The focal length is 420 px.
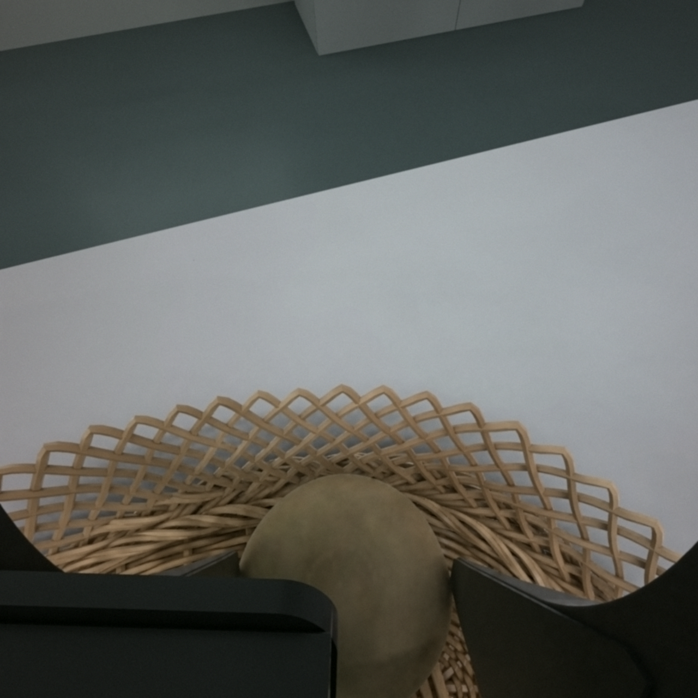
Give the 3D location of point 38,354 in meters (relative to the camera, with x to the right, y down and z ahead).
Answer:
(-0.178, 0.003, 0.239)

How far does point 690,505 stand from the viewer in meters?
0.193

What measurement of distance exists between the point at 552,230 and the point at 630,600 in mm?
256

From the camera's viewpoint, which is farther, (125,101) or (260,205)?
(125,101)

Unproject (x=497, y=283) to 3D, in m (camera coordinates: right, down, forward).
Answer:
(0.090, -0.040, 0.254)

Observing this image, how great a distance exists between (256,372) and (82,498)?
0.102 metres

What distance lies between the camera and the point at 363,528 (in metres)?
0.142

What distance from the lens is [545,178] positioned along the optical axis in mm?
295

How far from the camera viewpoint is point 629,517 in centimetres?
13.2

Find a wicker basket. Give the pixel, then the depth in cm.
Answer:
(462,518), 17.8 cm

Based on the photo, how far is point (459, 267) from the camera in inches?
10.25

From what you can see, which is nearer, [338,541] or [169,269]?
[338,541]

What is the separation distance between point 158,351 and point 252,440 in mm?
106

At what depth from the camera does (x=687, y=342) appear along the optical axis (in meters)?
0.232

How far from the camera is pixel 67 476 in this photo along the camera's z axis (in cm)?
20.7

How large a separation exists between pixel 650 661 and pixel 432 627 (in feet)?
0.294

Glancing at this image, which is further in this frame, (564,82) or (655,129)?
(564,82)

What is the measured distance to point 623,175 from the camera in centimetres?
29.4
